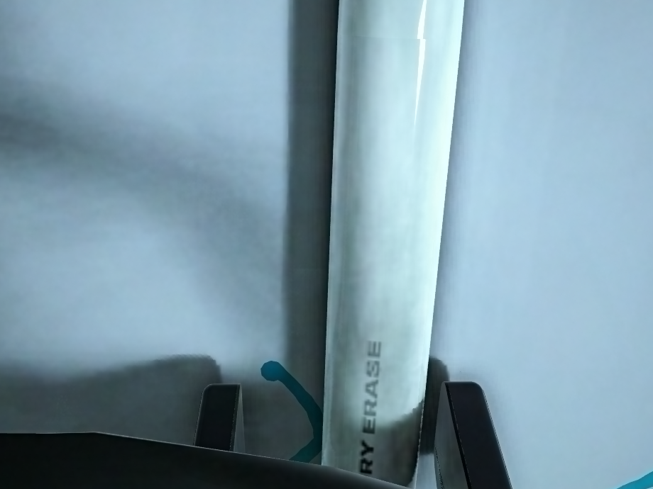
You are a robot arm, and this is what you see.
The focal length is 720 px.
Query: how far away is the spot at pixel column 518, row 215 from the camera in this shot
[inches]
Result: 5.0
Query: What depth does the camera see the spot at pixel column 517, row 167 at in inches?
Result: 4.9
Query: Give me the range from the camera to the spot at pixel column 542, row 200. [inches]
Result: 5.0
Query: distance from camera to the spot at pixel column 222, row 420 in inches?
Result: 4.7
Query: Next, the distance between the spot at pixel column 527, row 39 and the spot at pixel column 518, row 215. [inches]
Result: 1.2
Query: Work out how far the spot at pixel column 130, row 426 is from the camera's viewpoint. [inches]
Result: 5.6
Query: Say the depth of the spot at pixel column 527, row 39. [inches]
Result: 4.6
